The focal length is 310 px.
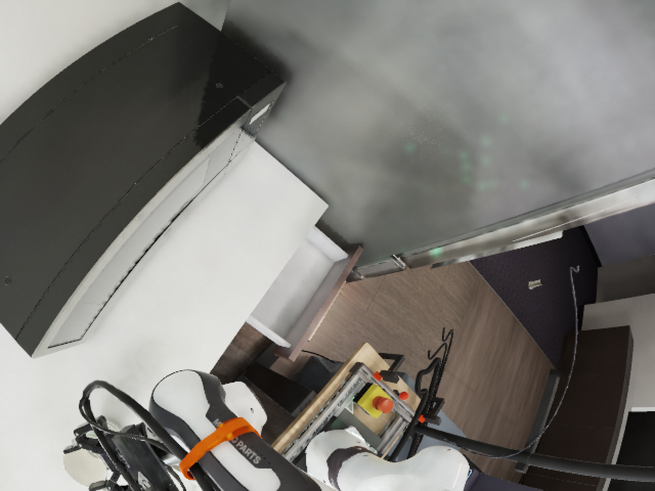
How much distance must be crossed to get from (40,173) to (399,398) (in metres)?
0.965

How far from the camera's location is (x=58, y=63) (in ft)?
1.150

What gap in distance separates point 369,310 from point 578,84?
66.39 inches

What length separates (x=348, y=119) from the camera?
59.5 cm

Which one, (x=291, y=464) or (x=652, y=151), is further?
(x=652, y=151)

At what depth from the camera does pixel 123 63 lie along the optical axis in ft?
1.260

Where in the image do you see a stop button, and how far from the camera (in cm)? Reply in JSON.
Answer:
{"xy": [368, 401], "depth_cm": 71.6}

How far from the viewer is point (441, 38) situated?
36.8cm

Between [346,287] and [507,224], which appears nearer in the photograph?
[507,224]

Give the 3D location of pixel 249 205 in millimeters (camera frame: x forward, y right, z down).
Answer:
(758, -194, -100)

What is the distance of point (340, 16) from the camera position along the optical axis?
0.416 m

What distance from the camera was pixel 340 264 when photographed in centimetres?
95.4

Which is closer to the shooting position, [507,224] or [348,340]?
[507,224]

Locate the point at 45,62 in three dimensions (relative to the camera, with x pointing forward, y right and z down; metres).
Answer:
(0.318, -0.488, -0.316)

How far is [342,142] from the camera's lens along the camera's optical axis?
0.658 meters

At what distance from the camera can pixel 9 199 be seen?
0.274m

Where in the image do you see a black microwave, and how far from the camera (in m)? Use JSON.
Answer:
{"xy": [93, 150], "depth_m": 0.348}

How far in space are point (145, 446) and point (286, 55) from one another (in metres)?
0.694

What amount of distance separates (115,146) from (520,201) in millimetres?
691
